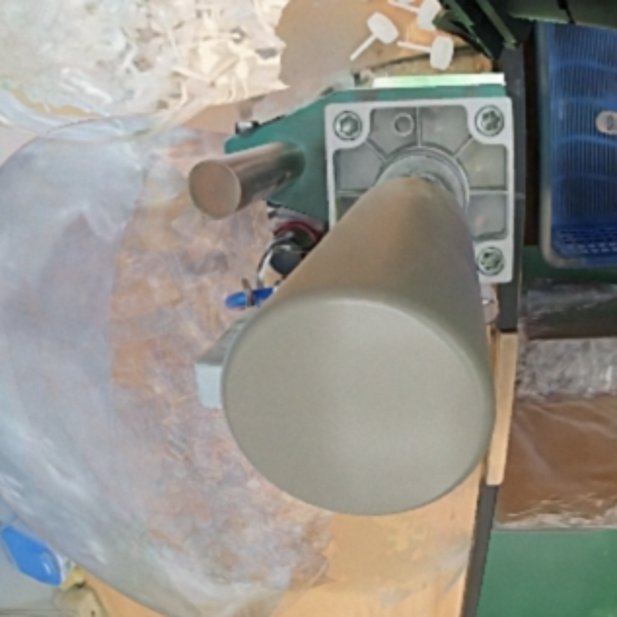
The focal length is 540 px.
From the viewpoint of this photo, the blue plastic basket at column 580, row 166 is sixty-eight centimetres away.
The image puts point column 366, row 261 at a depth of seven centimetres.
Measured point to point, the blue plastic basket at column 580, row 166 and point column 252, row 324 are seventy-six centimetres apart.
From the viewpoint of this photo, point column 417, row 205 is ten centimetres away.
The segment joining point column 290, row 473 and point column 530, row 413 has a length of one hundred twelve centimetres.
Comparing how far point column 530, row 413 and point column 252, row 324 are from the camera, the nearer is point column 252, row 324.
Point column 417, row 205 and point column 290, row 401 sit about six centimetres from each other.
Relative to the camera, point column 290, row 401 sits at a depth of seven centimetres.
